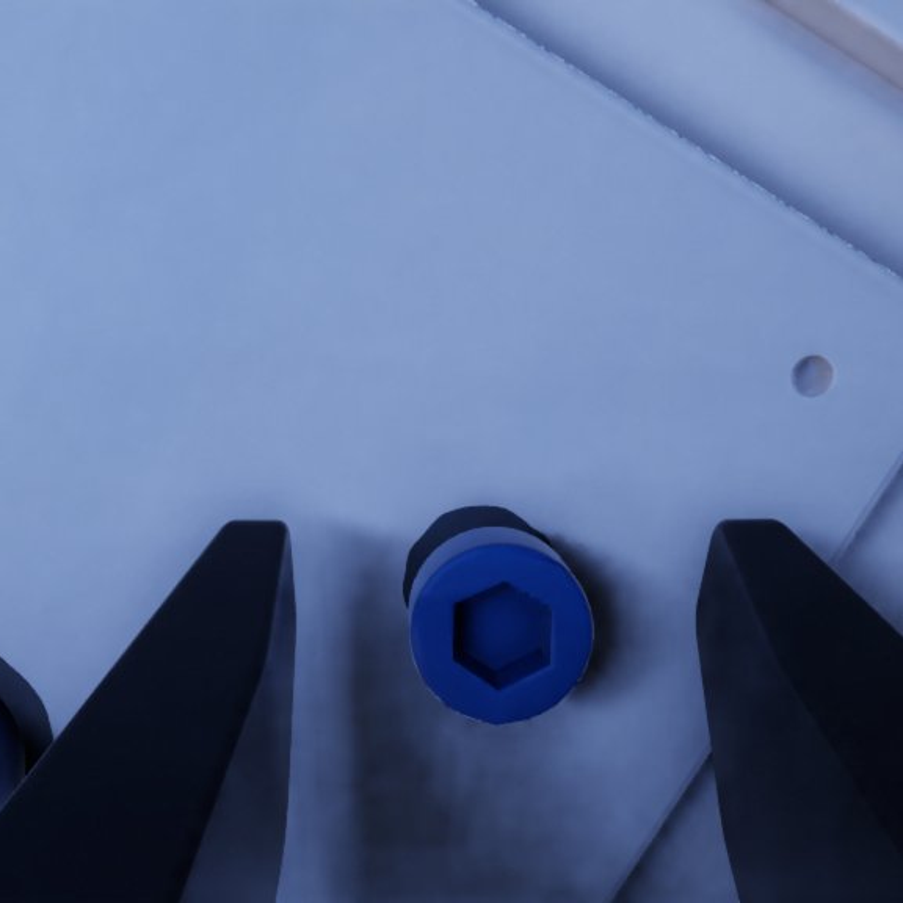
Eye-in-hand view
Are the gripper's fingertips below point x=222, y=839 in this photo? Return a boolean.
False.
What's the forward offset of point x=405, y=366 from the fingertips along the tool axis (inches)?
Approximately 0.8 inches.
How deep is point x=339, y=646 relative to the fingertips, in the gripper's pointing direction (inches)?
0.3 inches forward.
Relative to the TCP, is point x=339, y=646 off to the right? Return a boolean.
False
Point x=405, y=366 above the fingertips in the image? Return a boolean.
True.
